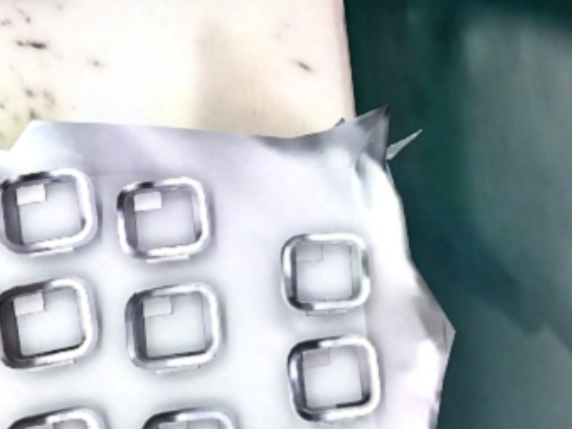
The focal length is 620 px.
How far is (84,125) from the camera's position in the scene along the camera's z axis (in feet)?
1.137

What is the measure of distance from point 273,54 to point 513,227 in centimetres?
27.1

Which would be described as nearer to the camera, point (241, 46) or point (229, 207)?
point (229, 207)

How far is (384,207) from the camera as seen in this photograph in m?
0.353

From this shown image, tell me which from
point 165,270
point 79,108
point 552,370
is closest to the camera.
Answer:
point 165,270

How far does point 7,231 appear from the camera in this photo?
1.082ft

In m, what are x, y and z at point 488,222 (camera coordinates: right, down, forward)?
(0.186, 0.008, 0.564)

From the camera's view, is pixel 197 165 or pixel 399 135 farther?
pixel 399 135

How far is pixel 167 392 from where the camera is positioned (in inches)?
13.30

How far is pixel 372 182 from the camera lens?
357 millimetres

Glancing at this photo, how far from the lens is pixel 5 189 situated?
33.1 centimetres

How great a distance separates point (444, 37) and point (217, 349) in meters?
0.395

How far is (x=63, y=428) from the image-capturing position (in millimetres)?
330

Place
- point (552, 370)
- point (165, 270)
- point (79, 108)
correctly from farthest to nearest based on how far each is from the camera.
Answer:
point (552, 370) → point (79, 108) → point (165, 270)

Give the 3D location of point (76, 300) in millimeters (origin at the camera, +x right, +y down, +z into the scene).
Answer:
(-112, 46, 336)

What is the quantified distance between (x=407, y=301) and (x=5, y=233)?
0.728ft

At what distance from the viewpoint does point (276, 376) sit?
345 millimetres

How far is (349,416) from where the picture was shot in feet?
1.096

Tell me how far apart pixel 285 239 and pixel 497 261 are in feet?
0.928

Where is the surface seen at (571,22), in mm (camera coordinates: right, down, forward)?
(283, -190, 598)

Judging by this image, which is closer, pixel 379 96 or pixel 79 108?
pixel 79 108

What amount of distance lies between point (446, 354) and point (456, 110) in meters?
0.294

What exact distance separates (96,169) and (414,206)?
0.307 m
